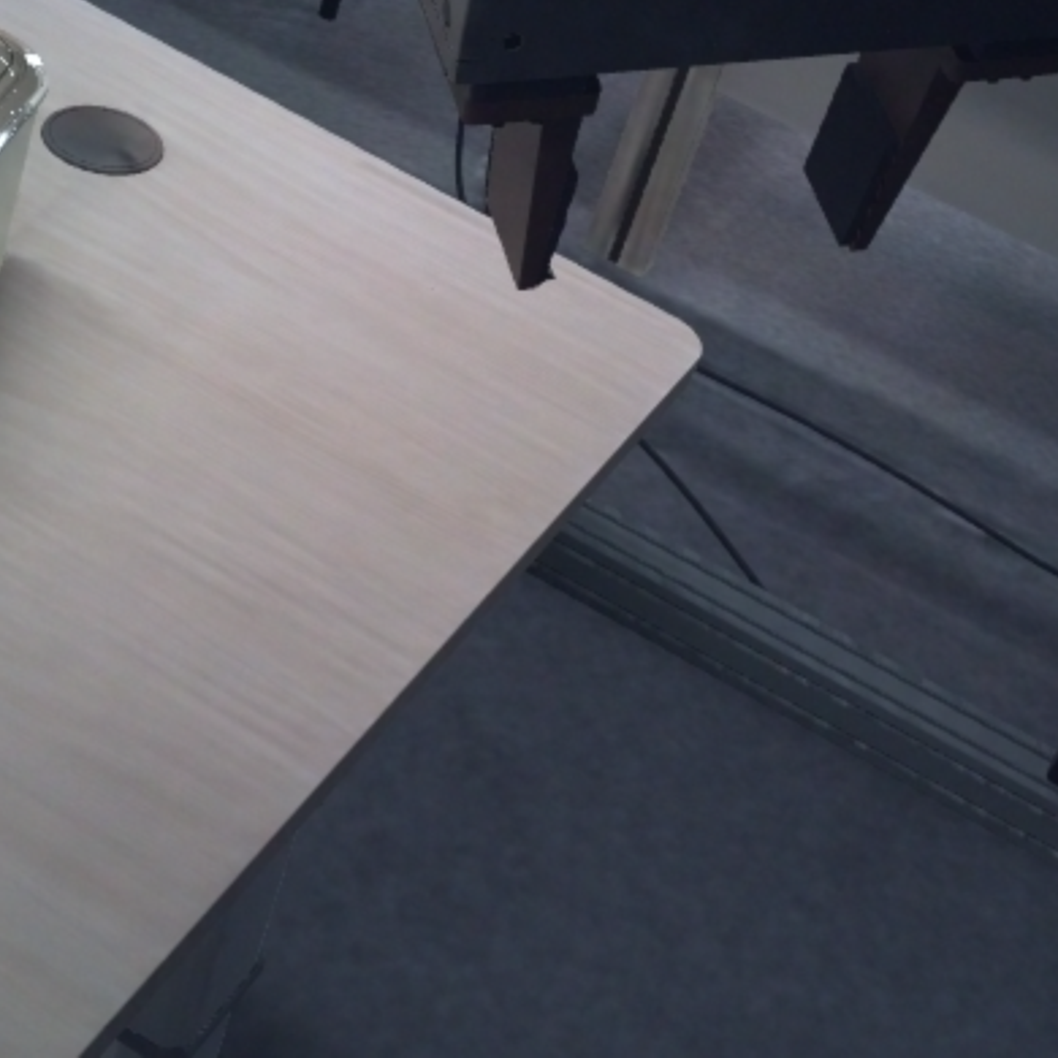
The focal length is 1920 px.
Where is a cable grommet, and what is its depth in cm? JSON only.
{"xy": [109, 134], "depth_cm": 79.3}
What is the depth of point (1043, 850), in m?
1.53
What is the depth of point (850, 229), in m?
0.44
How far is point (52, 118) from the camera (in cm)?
79.1
